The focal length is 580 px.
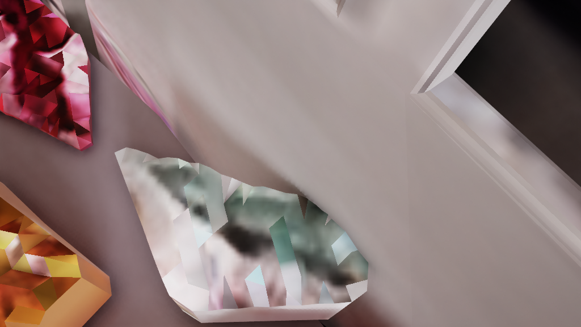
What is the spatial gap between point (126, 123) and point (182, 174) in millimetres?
64

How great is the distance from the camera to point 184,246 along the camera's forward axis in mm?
144

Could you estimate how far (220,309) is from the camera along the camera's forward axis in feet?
0.480

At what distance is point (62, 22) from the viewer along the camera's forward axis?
0.207 m

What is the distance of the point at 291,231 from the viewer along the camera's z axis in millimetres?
145

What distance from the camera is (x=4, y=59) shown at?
0.200 m

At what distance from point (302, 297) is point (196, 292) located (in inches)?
1.06

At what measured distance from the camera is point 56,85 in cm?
19.8

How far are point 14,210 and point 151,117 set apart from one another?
70 millimetres

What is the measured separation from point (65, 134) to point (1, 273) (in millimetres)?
69

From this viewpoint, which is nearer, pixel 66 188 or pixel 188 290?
pixel 188 290

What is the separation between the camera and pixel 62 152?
0.197 m

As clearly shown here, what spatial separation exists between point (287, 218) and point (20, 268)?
65 mm

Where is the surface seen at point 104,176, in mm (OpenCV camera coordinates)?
(-63, 4, 195)

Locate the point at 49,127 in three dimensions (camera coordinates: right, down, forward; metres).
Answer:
(-0.082, -0.012, 0.196)

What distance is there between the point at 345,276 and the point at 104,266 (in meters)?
0.086

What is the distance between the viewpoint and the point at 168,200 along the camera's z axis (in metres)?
0.147

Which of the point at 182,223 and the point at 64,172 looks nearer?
the point at 182,223

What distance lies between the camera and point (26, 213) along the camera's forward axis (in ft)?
0.519

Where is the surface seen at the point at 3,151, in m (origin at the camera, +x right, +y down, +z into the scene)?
(-0.097, -0.004, 0.195)

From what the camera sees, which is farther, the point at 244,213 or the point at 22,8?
the point at 22,8
